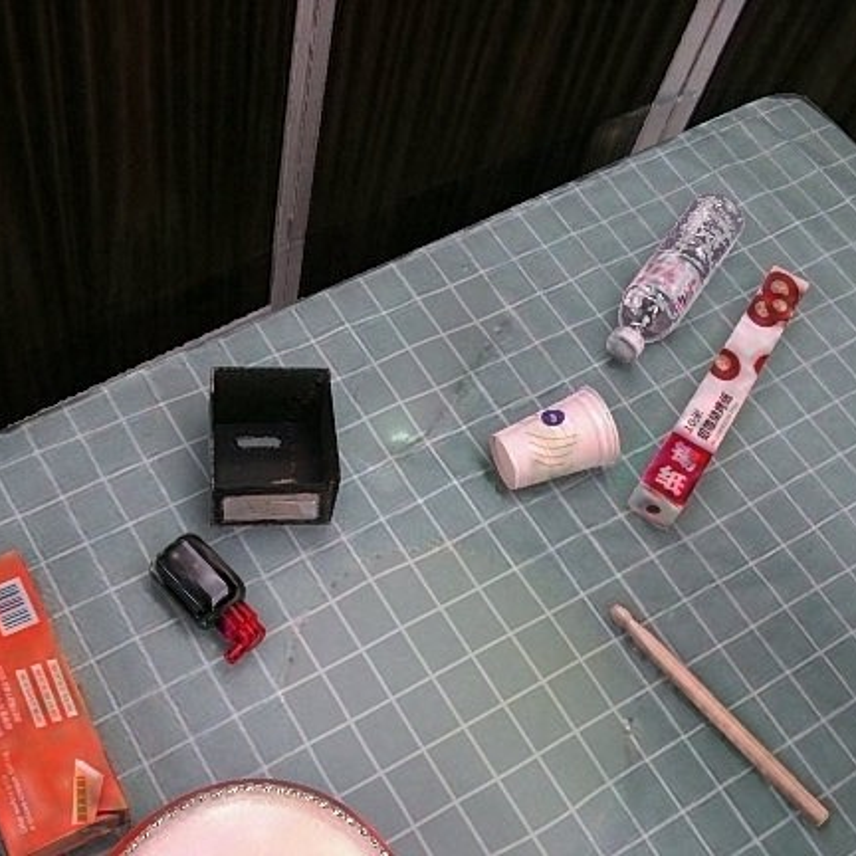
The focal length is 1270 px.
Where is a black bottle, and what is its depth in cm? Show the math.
Position in the image: (193, 595)
Edges: (164, 548), (225, 608)
Size in pixels = sqrt((225 - 164)**2 + (608 - 548)**2) = 86 px
Physical size ~ 7.2 cm
Distance = focal length * physical size / size in pixels = 1270 * 7.2 / 86 = 106.3 cm
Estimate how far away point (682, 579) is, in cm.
112.6
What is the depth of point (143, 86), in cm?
145.1
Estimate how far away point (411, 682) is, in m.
1.045
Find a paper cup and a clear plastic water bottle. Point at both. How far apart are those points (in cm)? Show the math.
Paper cup: pixel (524, 444), depth ~ 111.2 cm
Clear plastic water bottle: pixel (678, 288), depth ~ 122.3 cm
Difference in the image plane ~ 21.9 cm
Depth difference = 122.3 - 111.2 = 11.1 cm
Total distance = sqrt(difference in the image plane**2 + depth difference**2) = sqrt(21.9**2 + 11.1**2) = 24.6 cm
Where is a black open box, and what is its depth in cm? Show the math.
Position in the image: (282, 403)
Edges: (274, 367), (274, 525)
Size in pixels = 525 - 367 = 158 px
Physical size ~ 13.6 cm
Distance = focal length * physical size / size in pixels = 1270 * 13.6 / 158 = 109.3 cm
